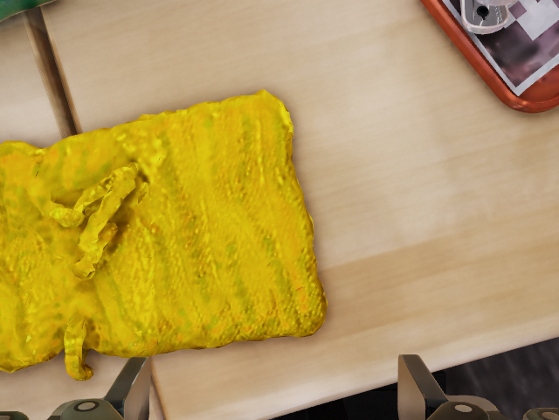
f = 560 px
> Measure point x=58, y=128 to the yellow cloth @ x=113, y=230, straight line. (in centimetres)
About 8.9 cm.
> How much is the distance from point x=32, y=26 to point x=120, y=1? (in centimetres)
About 6.8 cm.
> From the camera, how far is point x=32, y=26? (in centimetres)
About 40.5 cm.
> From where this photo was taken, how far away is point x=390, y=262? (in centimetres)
About 41.4 cm.
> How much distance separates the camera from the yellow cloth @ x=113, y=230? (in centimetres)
About 38.0 cm.
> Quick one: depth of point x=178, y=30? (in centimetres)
About 40.0 cm.
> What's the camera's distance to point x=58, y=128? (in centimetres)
About 40.3 cm.
